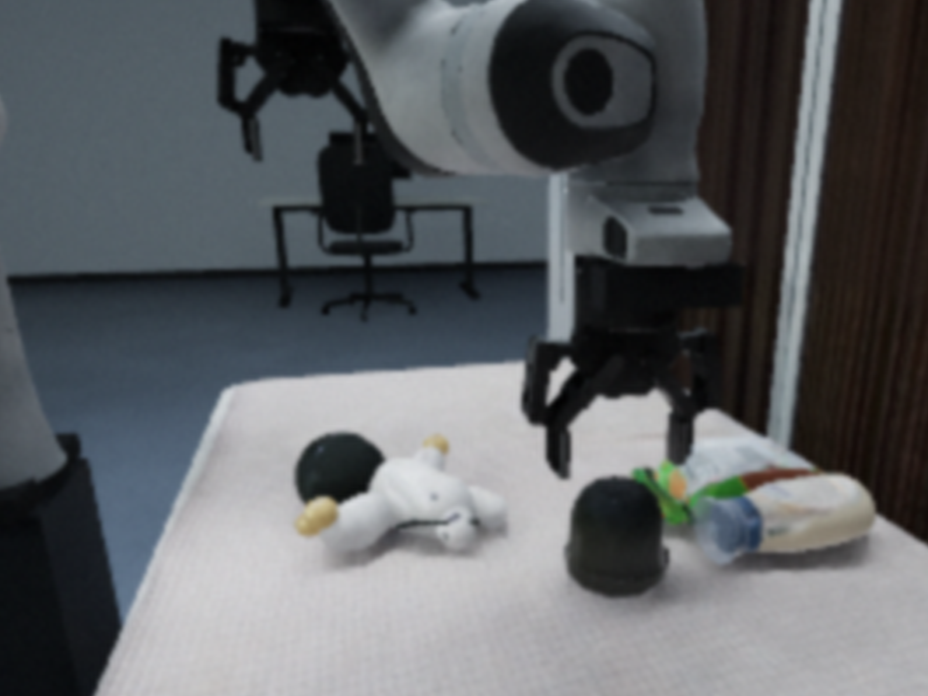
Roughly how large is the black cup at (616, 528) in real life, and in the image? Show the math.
Actual size ≈ 7.8 cm
Endpoints: (616, 475), (616, 579)
Size in pixels = 579 − 475 = 104 px
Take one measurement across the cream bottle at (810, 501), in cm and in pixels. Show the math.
Actual size ≈ 6.1 cm
Endpoints: (806, 476), (818, 548)
Size in pixels = √((818 − 806)² + (548 − 476)²) = 73 px
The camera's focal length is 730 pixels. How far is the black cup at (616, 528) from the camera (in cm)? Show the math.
Depth = focal length × actual size ÷ size in pixels = 730 × 7.8 ÷ 104 = 54.8 cm
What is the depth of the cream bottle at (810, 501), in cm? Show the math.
Depth = focal length × actual size ÷ size in pixels = 730 × 6.1 ÷ 73 = 61.0 cm
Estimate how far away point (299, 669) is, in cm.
46.4
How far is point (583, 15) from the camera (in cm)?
37.1
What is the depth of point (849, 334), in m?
1.08
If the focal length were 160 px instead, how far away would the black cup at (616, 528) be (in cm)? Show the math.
Depth = focal length × actual size ÷ size in pixels = 160 × 7.8 ÷ 104 = 12.0 cm
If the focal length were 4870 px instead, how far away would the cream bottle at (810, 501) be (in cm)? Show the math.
Depth = focal length × actual size ÷ size in pixels = 4870 × 6.1 ÷ 73 = 406.9 cm
